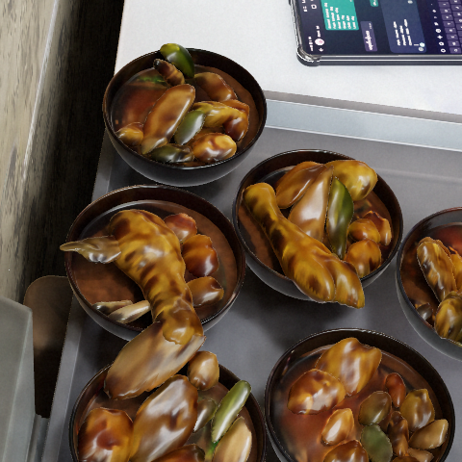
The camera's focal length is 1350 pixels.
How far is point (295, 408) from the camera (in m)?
0.758
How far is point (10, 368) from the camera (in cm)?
68.9
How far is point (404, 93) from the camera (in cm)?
96.8
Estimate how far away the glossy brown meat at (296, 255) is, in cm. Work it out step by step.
True size ≈ 2.7 cm
Edge pixels: (283, 270), (313, 238)
Size in pixels = √((313 - 283)² + (270 - 238)²) = 44 px
Distance = focal length × true size / size in pixels = 1350 × 2.7 / 44 = 82.8 cm
